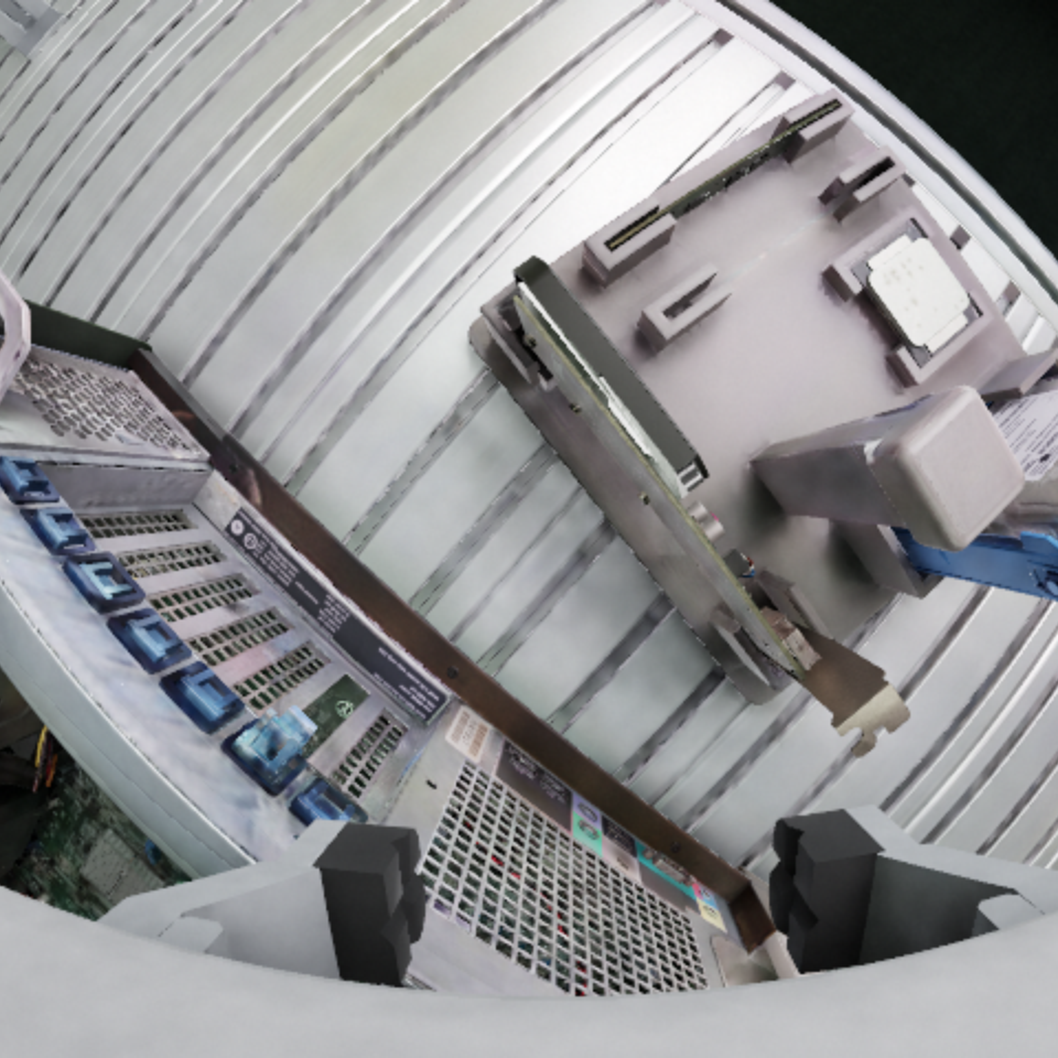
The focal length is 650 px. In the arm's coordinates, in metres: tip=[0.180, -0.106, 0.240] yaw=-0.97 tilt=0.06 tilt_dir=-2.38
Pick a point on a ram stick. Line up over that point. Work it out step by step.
Ram stick: at (686, 203)
Going straight down, the gripper lands at: (581, 622)
Error right in the picture ≈ 0.048 m
Error up in the picture ≈ 0.176 m
Picture right, in the arm's axes = (cos(yaw), sin(yaw)) = (cos(-0.97), sin(-0.97)) = (0.565, -0.825)
Picture up, in the arm's axes = (-sin(yaw), cos(yaw)) = (0.825, 0.565)
Move = error right × picture right + error up × picture up = 0.048 × (0.565, -0.825) + 0.176 × (0.825, 0.565) = (0.172, 0.060) m
New position = tip + move = (0.180, -0.106) + (0.172, 0.060) = (0.352, -0.046) m
Length of the move = √(0.172² + 0.060²) = 0.182 m
Lined up already (within 0.02 m)? 0.182 ≥ 0.02, so no
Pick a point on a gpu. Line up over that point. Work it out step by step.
Gpu: at (869, 708)
Going straight down, the gripper lands at: (581, 622)
Error right in the picture ≈ 0.071 m
Error up in the picture ≈ 0.000 m
Picture right, in the arm's axes = (cos(yaw), sin(yaw)) = (cos(-0.97), sin(-0.97)) = (0.565, -0.825)
Picture up, in the arm's axes = (-sin(yaw), cos(yaw)) = (0.825, 0.565)
Move = error right × picture right + error up × picture up = 0.071 × (0.565, -0.825) + 0.000 × (0.825, 0.565) = (0.040, -0.059) m
New position = tip + move = (0.180, -0.106) + (0.040, -0.059) = (0.220, -0.165) m
Length of the move = √(0.040² + (-0.059)²) = 0.071 m
Lined up already (within 0.02 m)? 0.071 ≥ 0.02, so no
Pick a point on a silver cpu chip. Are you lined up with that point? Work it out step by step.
Silver cpu chip: at (904, 283)
Going straight down, the gripper lands at: (581, 622)
Error right in the picture ≈ 0.146 m
Error up in the picture ≈ 0.147 m
Picture right, in the arm's axes = (cos(yaw), sin(yaw)) = (cos(-0.97), sin(-0.97)) = (0.565, -0.825)
Picture up, in the arm's axes = (-sin(yaw), cos(yaw)) = (0.825, 0.565)
Move = error right × picture right + error up × picture up = 0.146 × (0.565, -0.825) + 0.147 × (0.825, 0.565) = (0.204, -0.037) m
New position = tip + move = (0.180, -0.106) + (0.204, -0.037) = (0.384, -0.143) m
Length of the move = √(0.204² + (-0.037)²) = 0.207 m
Lined up (within 0.02 m)? 0.207 ≥ 0.02, so no
